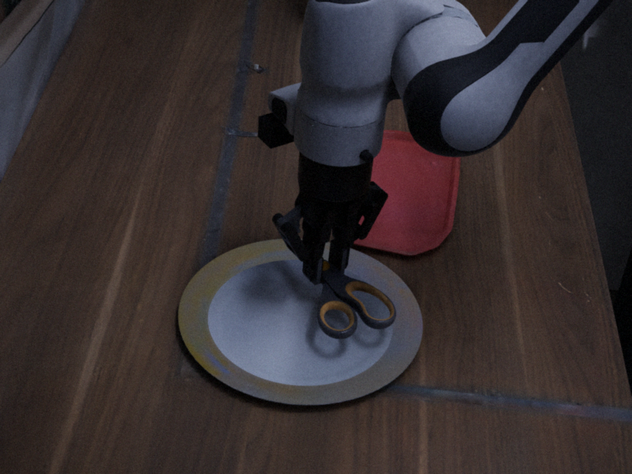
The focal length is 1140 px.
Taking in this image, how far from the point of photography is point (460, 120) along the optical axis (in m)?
0.99

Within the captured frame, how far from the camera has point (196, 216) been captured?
1377mm

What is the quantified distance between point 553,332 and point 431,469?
0.828 feet

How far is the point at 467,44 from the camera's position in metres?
1.01

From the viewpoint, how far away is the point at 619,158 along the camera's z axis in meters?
2.46

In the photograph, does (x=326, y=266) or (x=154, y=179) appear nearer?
(x=326, y=266)

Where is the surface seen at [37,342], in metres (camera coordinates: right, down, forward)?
(-0.289, 0.110, 1.191)

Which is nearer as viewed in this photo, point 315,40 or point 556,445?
point 315,40

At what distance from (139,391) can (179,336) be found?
0.289 ft

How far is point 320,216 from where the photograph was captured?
1.17 metres

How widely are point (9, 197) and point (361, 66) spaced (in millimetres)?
544

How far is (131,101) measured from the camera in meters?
1.57

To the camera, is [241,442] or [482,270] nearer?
[241,442]

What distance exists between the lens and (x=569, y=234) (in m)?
1.40

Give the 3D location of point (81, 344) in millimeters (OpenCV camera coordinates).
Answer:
(-244, 112, 1193)

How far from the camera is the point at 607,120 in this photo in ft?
7.88

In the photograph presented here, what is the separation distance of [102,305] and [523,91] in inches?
20.41
